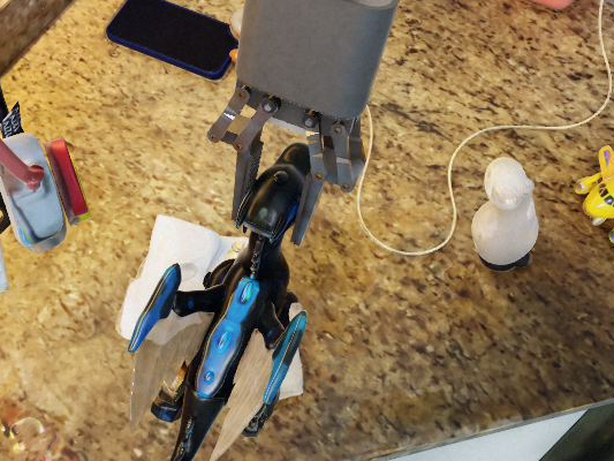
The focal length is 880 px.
Tell me how far into the scene the dark blue smartphone @ (211, 44) sits, measured from the camera. Answer in m. Roughly is fine.
0.99

The point at (566, 425) nearer to the lens than the black toy dragon @ (195, 375)?
No.

Would the point at (408, 310) be more than 2 metres from the camera in this shot?
No.

Tell me the distance from the camera to the point at (388, 410). Answer in m. Roughly is fine.
0.80

Say the depth of the point at (6, 237). Answer in m. Roughly is fine.
0.88

Could you estimate how far the point at (537, 277) is from the camera? Answer in m. Roughly is fine.
0.87

